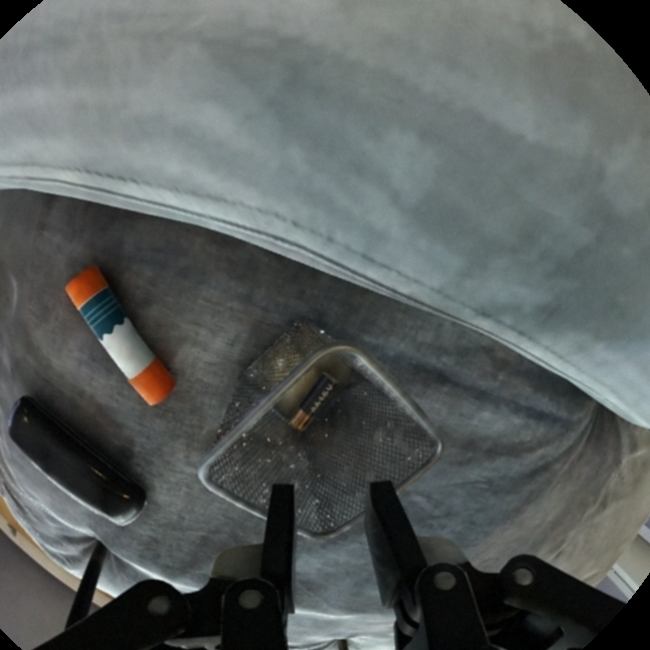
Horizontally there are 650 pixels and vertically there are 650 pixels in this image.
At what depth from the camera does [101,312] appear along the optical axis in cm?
14.6

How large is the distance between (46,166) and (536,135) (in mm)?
134

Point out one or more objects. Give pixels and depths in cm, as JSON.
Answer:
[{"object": "small battery", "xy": [314, 404], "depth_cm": 21.0}, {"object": "mesh stationery holder", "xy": [286, 389], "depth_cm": 10.7}, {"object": "glue stick", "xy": [116, 331], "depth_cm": 15.4}, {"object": "black glasses case", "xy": [119, 491], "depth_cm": 18.0}]

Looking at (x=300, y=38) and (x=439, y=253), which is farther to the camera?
(x=439, y=253)

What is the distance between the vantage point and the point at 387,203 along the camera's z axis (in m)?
0.05

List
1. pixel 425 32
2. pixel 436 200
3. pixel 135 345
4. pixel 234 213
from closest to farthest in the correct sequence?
pixel 425 32 < pixel 436 200 < pixel 234 213 < pixel 135 345

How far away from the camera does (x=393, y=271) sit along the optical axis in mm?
71

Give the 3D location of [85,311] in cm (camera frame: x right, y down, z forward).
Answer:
(-15.2, -1.0, 14.1)

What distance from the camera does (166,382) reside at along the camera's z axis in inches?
7.00

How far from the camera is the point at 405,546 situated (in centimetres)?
5.5

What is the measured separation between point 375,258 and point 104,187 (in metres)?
0.09

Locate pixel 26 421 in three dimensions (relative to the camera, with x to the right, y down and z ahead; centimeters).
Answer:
(-25.5, 8.2, 14.4)

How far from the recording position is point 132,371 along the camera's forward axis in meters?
0.16

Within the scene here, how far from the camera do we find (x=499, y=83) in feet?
0.10

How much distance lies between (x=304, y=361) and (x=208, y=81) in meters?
0.09

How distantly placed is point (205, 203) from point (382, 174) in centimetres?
4.7

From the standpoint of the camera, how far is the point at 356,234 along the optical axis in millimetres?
63

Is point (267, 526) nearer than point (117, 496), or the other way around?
point (267, 526)
